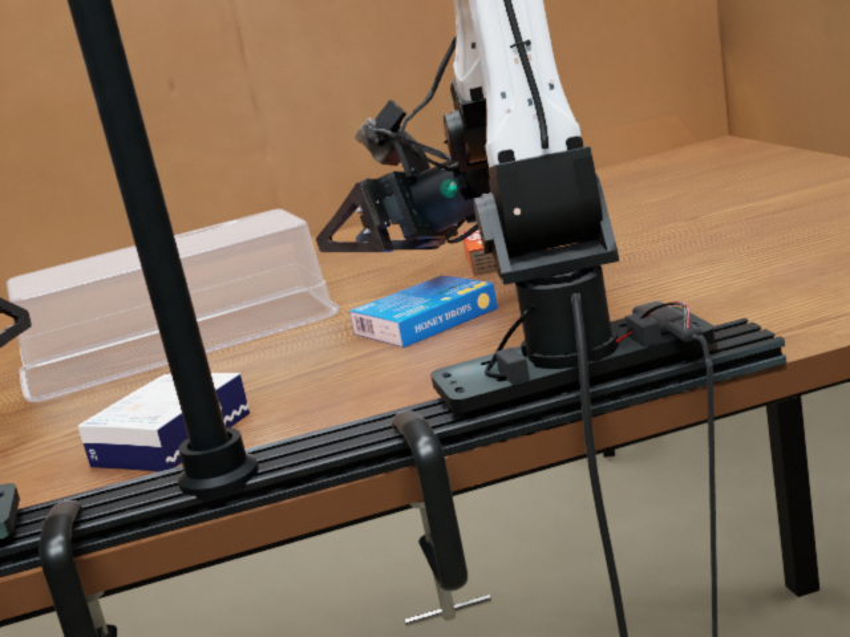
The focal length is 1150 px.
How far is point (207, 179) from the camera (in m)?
1.49
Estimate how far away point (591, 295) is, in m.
0.79
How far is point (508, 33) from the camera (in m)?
0.79
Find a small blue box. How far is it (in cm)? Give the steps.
Pixel: (426, 303)
Opposite edges: (359, 335), (493, 283)
Apparent size = sqrt((493 - 359)**2 + (335 - 283)**2) = 144 px
Real size ~ 13.5 cm
Distance = focal length * real size / apparent size = 1150 * 13.5 / 144 = 107.8 cm
